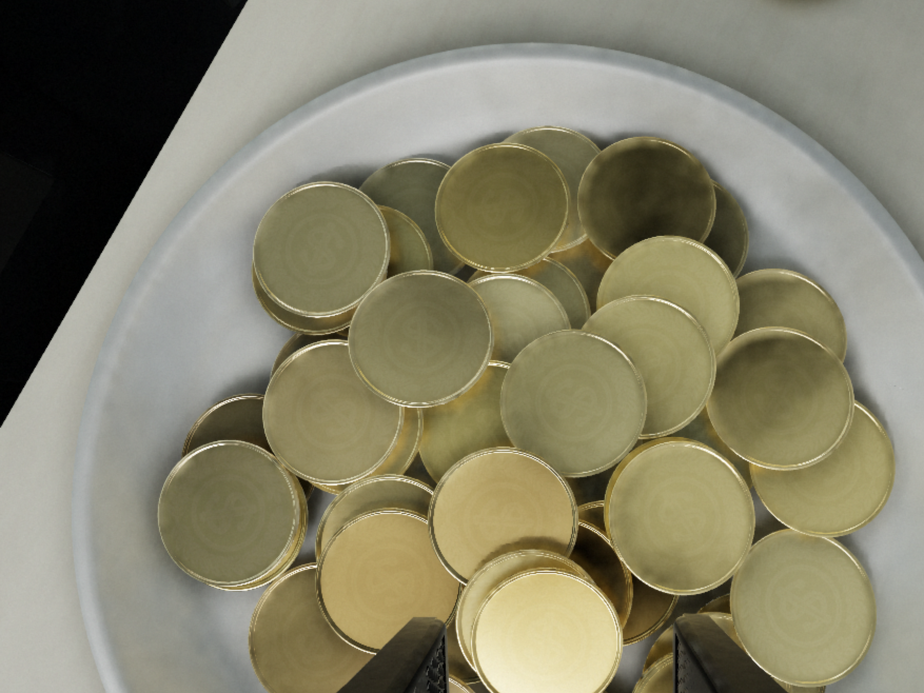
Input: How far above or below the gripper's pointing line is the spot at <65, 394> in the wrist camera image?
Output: Up 33 millimeters.
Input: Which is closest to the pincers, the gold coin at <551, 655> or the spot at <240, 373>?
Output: The gold coin at <551, 655>.
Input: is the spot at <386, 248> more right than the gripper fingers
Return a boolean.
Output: False
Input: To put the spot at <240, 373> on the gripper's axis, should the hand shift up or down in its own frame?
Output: Up.
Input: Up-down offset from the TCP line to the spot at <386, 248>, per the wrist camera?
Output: Up 70 millimeters.
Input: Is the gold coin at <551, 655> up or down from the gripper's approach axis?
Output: Down.
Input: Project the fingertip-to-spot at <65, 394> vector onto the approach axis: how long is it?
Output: 57 millimeters.
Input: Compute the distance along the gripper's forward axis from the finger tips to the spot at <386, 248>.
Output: 56 millimeters.
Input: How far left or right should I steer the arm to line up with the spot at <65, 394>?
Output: Left 125 millimeters.
